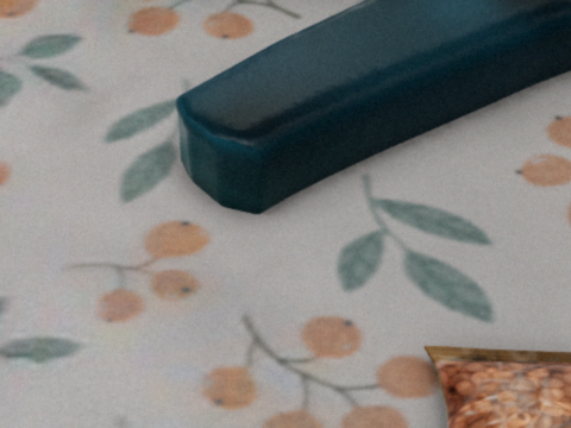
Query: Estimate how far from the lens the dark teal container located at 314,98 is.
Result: Approximately 65.4 cm.
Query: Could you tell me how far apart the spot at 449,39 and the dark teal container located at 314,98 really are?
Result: Approximately 6.5 cm.
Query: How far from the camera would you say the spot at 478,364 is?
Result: Approximately 58.1 cm.
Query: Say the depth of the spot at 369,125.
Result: Approximately 66.7 cm.
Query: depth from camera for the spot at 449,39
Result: Approximately 68.2 cm.
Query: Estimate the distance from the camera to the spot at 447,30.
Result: Approximately 68.7 cm.
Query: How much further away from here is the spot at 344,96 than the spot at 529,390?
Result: Approximately 9.5 cm.
